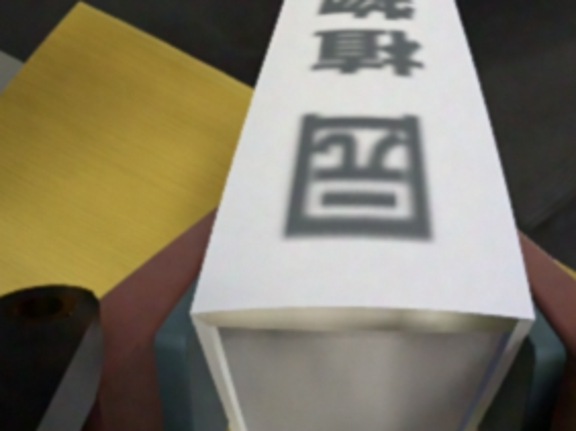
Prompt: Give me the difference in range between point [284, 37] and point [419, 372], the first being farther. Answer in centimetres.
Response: 3.0

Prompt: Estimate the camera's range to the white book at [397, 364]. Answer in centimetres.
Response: 5.9

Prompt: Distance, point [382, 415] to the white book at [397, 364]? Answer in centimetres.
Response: 1.3

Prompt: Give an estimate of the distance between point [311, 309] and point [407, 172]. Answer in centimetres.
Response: 2.1

